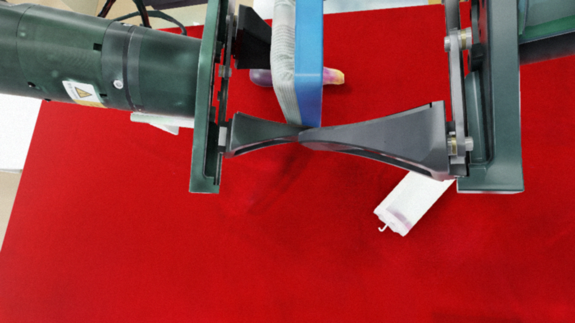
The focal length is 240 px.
the white cylinder seen at (x=419, y=190) depth:
0.310 metres
closer one (the point at (x=443, y=266), the point at (x=3, y=130)):
the point at (x=443, y=266)
the point at (x=567, y=161) vs the point at (x=426, y=25) nearer:
the point at (x=567, y=161)
the point at (x=495, y=79) camera distance:
0.086 metres
camera range to the point at (x=33, y=296):
0.413 metres
spatial distance the white cylinder seen at (x=419, y=190) to the point at (x=92, y=289):
0.526 metres
the point at (x=495, y=79) ↔ the point at (x=443, y=266) distance:
0.329 metres
the point at (x=92, y=289) camera distance:
0.400 metres
